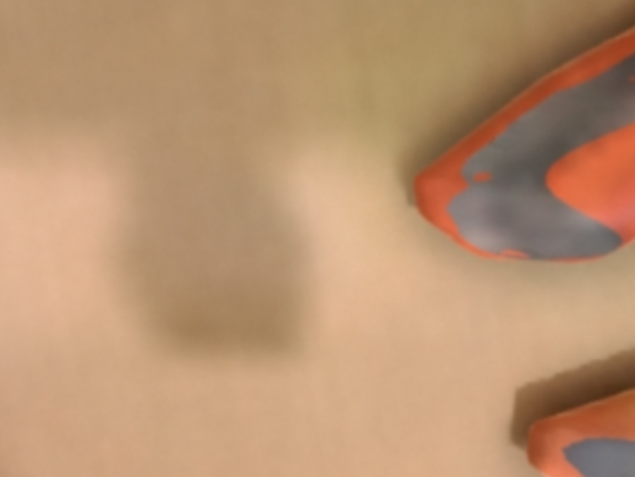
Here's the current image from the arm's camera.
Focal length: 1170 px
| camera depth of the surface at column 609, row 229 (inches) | 5 |
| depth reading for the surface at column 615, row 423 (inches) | 6 |
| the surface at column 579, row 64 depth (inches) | 6 |
